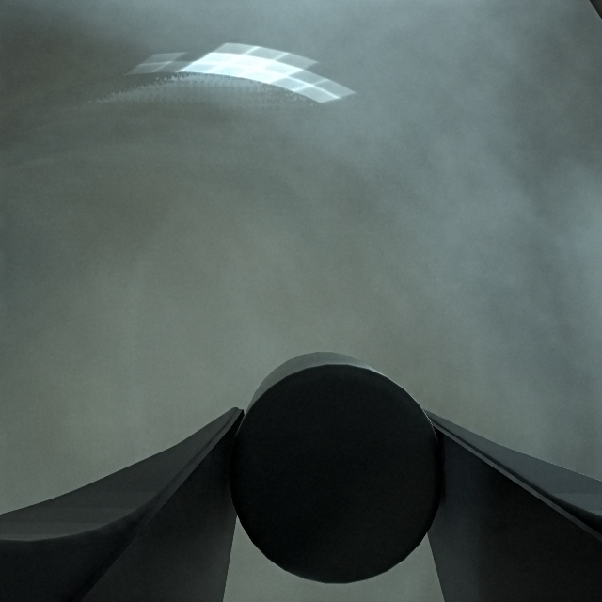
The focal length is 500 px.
depth to the black cap at column 323, row 421 ... 9.4 centimetres.
foreground pick, the spot at column 137, row 124 vs the spot at column 287, row 455 ... The spot at column 287, row 455.
depth reading for the spot at column 494, row 229 ... 18.8 centimetres.
